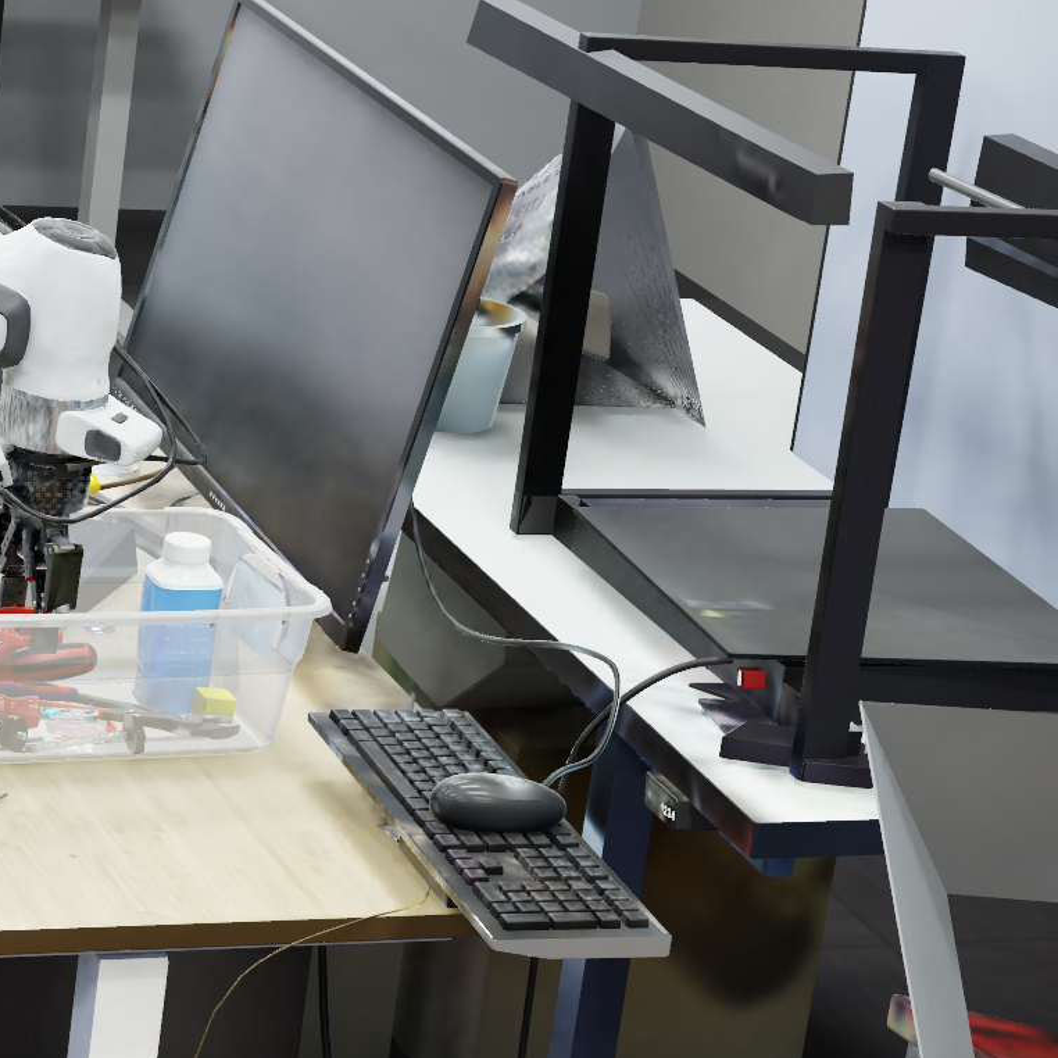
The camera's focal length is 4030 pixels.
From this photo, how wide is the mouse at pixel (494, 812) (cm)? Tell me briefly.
4 centimetres or so.
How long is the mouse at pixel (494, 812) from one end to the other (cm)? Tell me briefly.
About 11 centimetres, I think.
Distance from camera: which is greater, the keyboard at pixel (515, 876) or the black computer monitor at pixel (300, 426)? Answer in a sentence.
The black computer monitor is the more distant one.
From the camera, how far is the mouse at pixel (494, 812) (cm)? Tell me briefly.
307 centimetres from the camera.
